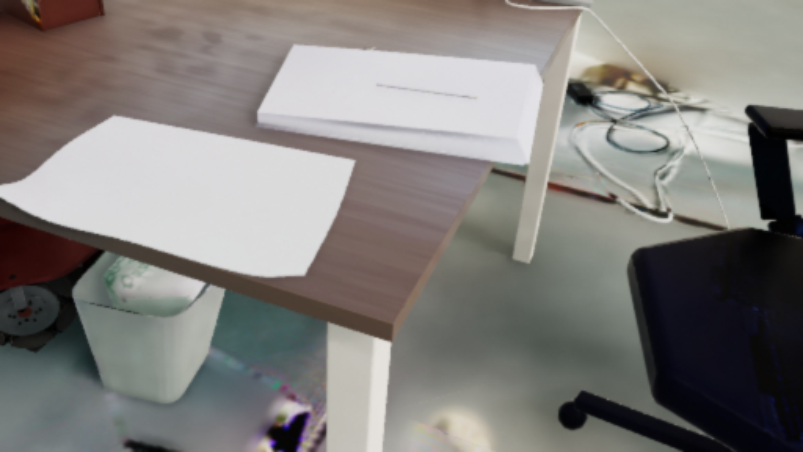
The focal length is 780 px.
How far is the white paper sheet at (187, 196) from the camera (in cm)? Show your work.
Real size: about 31.7 cm
Edges: (37, 168), (332, 223)
Size in the image = sqrt((332 - 37)^2 + (223 - 168)^2) = 300 px
Distance = focal length * real size / size in the image = 780 * 31.7 / 300 = 82.4 cm
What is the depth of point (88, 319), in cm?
141.1
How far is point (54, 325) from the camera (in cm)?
161.5
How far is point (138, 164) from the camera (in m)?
0.836
